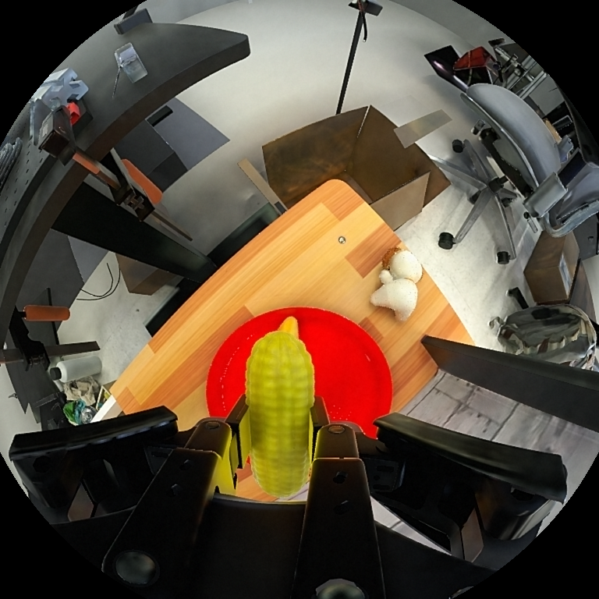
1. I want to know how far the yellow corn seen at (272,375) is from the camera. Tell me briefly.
About 8 cm from the camera.
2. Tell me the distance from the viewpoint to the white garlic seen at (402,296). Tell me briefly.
Estimated at 19 cm.
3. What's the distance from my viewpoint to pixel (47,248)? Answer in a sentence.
I'd estimate 77 cm.
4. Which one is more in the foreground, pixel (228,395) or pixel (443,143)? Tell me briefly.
Closer: pixel (228,395)
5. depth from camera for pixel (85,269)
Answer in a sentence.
It's 77 cm away.
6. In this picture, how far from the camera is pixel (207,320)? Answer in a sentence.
I'd estimate 22 cm.
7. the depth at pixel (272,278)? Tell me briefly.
23 cm.
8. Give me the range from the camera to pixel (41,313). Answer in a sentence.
The camera is 19 cm from pixel (41,313).
